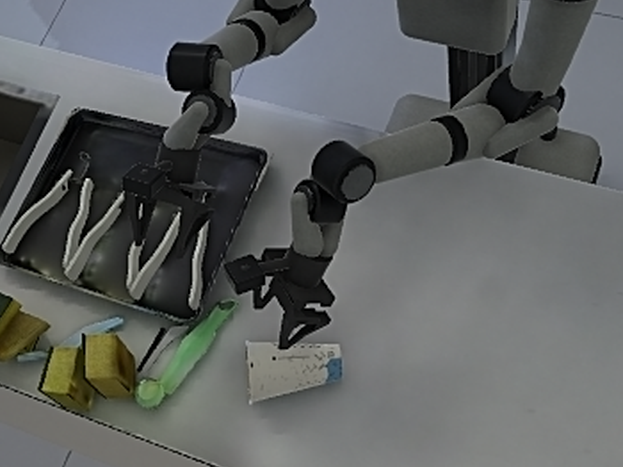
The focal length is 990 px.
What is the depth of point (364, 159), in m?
1.20
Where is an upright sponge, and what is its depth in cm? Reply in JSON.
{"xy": [64, 373], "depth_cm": 139.5}
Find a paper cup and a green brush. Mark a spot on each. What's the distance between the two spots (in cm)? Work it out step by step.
Paper cup: at (296, 366), depth ~ 136.5 cm
Green brush: at (145, 394), depth ~ 142.3 cm
Offset across the image ~ 22.1 cm
Depth offset = 142.3 - 136.5 = 5.8 cm
Distance = sqrt(offset across the image**2 + depth offset**2) = sqrt(22.1**2 + 5.8**2) = 22.8 cm
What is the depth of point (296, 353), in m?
1.37
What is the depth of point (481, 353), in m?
1.39
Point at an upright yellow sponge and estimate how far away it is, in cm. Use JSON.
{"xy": [113, 364], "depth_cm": 138.2}
